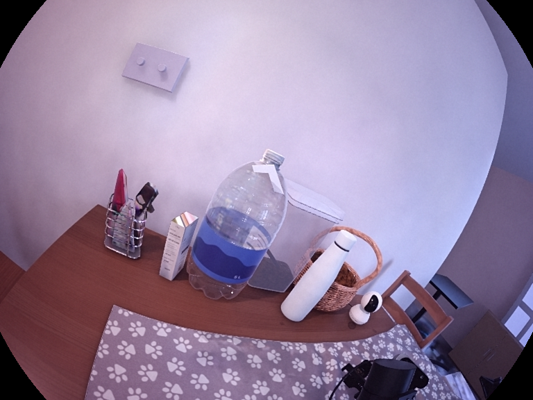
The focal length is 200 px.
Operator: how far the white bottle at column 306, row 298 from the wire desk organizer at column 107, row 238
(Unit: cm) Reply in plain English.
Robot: Estimated: 48.4 cm.
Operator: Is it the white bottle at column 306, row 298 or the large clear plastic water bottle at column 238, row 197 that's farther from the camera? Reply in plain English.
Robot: The white bottle, I'd say.
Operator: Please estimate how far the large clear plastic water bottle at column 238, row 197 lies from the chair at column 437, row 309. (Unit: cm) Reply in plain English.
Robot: roughly 84.5 cm
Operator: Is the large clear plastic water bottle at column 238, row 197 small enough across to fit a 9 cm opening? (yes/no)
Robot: No.
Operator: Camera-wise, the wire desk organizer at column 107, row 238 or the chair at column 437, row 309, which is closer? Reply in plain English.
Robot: The wire desk organizer, by the look of it.
